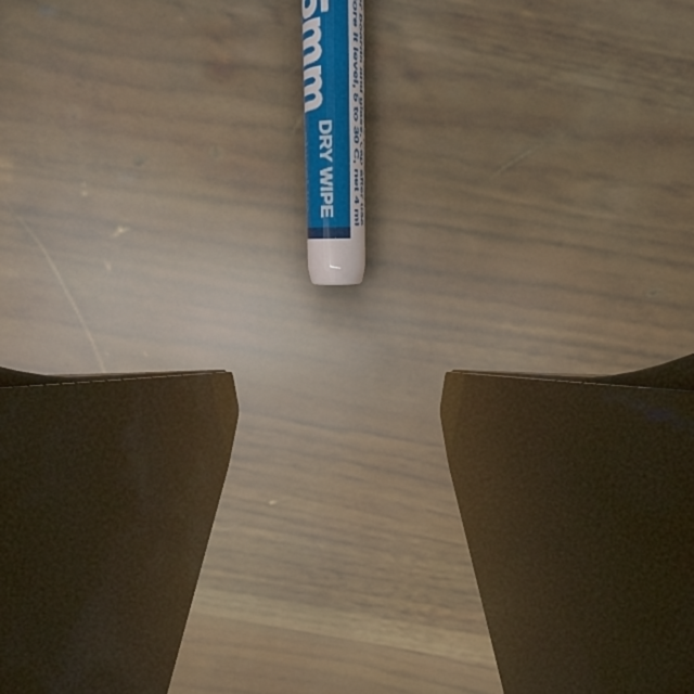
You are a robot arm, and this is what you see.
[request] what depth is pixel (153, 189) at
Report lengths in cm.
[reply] That's 18.2 cm.
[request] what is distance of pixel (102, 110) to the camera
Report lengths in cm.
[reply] Depth: 17.7 cm.
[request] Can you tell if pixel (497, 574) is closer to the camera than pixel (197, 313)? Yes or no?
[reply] Yes.
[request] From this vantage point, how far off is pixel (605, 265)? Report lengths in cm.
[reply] It's roughly 18.6 cm from the lens.
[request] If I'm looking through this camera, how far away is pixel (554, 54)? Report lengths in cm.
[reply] 17.4 cm or so.
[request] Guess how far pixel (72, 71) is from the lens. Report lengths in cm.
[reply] It's 17.5 cm away.
